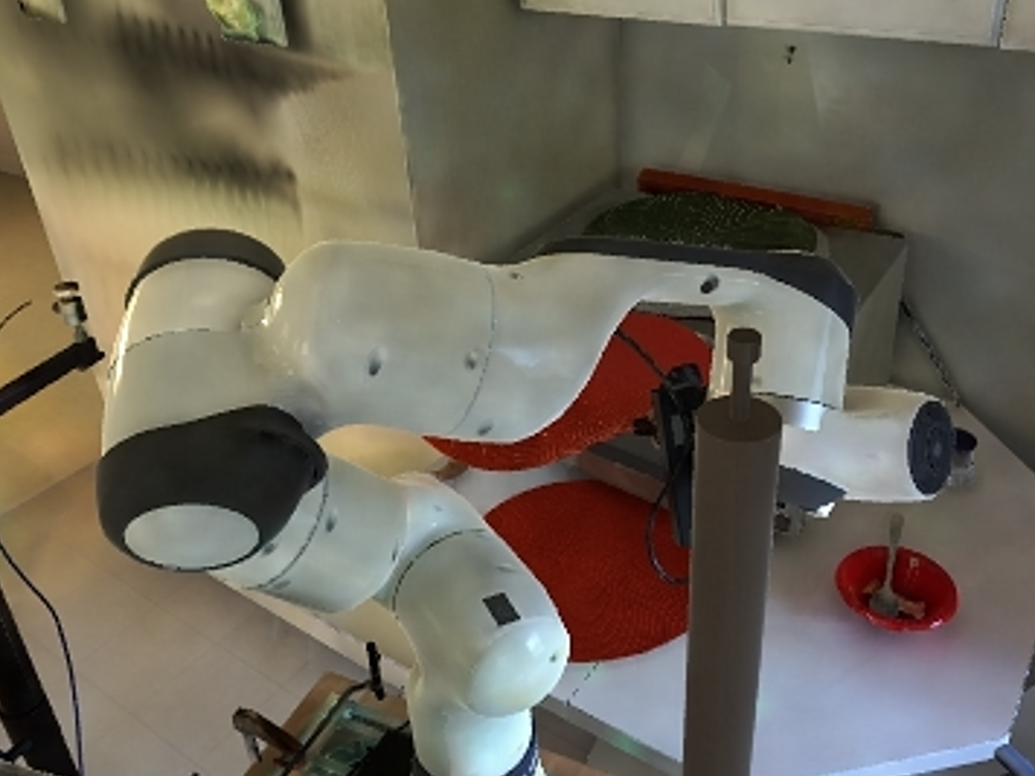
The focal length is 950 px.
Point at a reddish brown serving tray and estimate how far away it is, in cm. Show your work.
Pixel: (652, 178)
Edge pixels: (637, 178), (872, 220)
Apparent size = √((872 − 637)² + (220 − 178)²) = 239 px
Physical size ≈ 43.2 cm
Distance from the camera = focal length × physical size / apparent size = 950 × 43.2 / 239 = 171.7 cm
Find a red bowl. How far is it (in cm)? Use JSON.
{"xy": [853, 571], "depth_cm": 127.3}
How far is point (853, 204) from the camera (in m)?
1.62
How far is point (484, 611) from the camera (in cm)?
71.6
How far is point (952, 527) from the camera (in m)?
1.39
